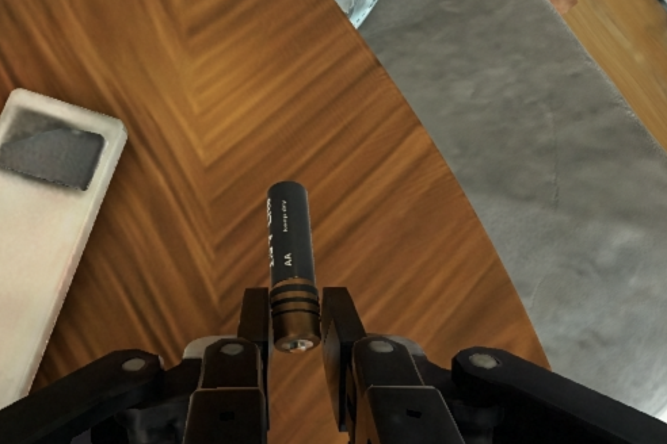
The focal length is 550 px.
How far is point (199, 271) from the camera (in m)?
0.227
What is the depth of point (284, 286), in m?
0.154
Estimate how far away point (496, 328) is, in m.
0.252
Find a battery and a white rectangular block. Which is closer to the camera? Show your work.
Battery: pixel (293, 206), depth ≈ 16.9 cm
White rectangular block: pixel (33, 192), depth ≈ 20.4 cm
Depths: 16.9 < 20.4
Closer: battery
